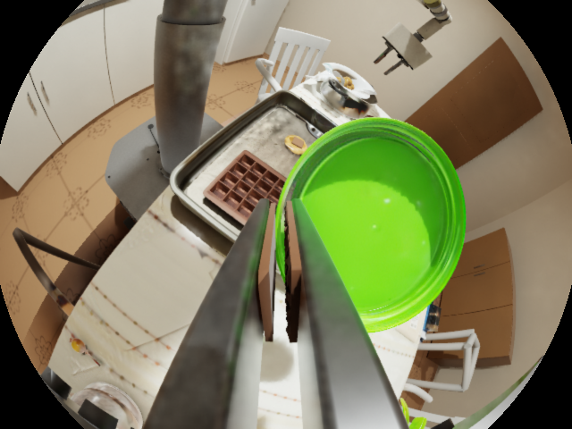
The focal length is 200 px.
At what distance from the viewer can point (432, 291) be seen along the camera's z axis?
86 millimetres

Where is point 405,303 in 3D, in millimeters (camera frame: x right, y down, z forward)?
(67, 50, 93)

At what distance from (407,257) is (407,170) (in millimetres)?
48

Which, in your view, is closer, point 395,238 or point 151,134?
point 395,238

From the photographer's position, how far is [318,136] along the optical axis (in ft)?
1.73

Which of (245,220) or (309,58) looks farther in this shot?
(309,58)

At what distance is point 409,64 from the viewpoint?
16.70 inches

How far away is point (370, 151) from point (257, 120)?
1.412ft

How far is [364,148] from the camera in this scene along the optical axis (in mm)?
92

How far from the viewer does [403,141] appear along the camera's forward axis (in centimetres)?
9.1

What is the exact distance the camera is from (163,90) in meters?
0.36

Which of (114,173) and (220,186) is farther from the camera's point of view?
(114,173)

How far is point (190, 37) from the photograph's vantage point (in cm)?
25.9

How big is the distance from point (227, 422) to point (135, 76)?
5.896 feet

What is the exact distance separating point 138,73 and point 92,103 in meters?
0.41

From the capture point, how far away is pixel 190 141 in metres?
0.57

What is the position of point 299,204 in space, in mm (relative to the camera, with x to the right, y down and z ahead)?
(5, -4, 74)

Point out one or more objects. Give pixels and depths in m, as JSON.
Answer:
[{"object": "silver pot", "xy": [352, 108], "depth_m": 0.611}, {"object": "tan dough disc", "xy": [298, 148], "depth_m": 0.460}]
